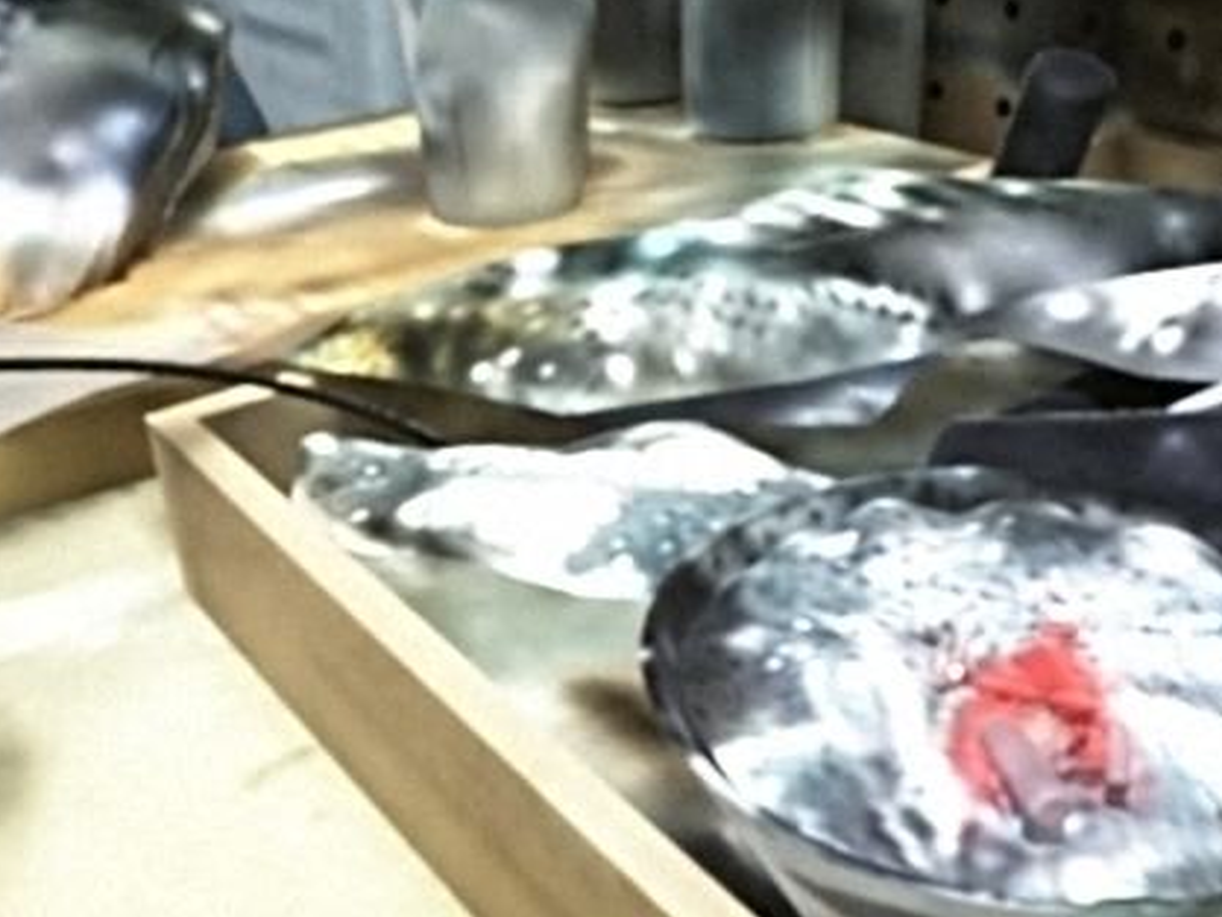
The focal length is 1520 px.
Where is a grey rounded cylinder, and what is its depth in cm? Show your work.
Position in the image: (493, 112)
Opposite edges: (410, 89), (589, 89)
Size in the image = 589 - 410 = 179 px
Real size ≈ 4.2 cm
Depth = focal length × real size / size in the image = 1520 × 4.2 / 179 = 35.7 cm
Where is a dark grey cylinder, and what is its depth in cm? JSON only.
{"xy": [783, 7], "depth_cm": 37.3}
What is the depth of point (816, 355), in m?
0.232
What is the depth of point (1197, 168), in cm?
32.7
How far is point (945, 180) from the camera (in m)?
0.262
